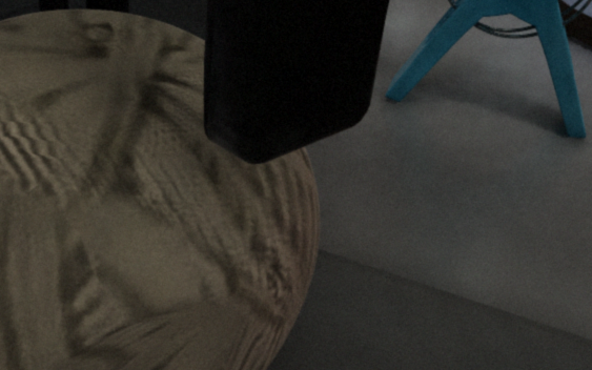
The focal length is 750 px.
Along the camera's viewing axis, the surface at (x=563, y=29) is 10.9 inches out.
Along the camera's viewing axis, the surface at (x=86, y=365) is 4.0 inches out.
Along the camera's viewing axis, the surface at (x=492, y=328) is 7.1 inches out.
